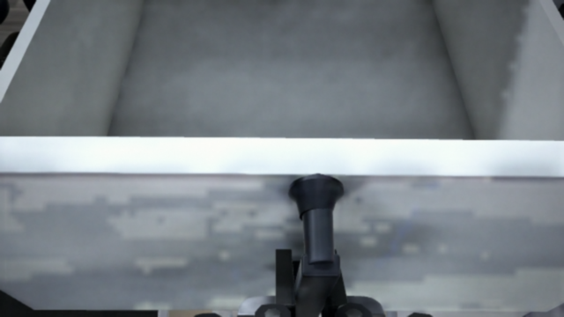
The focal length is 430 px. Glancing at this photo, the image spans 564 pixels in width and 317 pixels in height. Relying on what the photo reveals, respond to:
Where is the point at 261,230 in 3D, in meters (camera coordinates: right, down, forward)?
(-0.008, 0.029, 0.177)

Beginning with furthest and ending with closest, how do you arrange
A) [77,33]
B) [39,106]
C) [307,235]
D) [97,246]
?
[77,33], [39,106], [97,246], [307,235]

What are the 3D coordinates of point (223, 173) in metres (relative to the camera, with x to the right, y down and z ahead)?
(-0.019, 0.005, 0.141)

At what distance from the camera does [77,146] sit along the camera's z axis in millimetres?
147

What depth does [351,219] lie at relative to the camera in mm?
168

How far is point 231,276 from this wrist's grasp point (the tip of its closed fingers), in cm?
5.8

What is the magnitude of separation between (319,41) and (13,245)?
29.7 cm

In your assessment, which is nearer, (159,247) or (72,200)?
(72,200)

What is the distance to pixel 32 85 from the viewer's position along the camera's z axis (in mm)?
232

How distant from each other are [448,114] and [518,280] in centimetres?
15.9

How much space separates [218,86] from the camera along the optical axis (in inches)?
14.36

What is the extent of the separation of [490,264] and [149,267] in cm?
16.6

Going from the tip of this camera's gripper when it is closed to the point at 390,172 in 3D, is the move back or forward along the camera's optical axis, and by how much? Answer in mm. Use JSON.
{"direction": "back", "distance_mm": 39}

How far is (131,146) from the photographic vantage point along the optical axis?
0.147 m

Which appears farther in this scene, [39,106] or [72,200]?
[39,106]

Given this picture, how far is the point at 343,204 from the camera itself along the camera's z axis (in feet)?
0.519

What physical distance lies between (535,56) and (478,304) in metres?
0.154

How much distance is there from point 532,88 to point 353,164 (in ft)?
0.589

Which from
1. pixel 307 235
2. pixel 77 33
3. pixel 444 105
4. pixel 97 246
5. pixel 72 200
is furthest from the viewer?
pixel 444 105

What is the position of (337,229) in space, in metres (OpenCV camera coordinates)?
(0.022, 0.029, 0.176)

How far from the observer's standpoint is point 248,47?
15.47 inches

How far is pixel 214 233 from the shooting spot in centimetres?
17.9

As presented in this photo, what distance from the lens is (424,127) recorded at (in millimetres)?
342

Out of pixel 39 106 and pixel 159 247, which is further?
pixel 39 106

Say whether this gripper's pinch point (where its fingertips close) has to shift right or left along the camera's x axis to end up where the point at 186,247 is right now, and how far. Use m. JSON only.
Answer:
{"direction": "left", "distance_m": 0.052}

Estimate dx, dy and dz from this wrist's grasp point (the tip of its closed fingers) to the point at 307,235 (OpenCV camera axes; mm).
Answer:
(-2, -22, -46)

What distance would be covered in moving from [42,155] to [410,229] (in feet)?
0.457
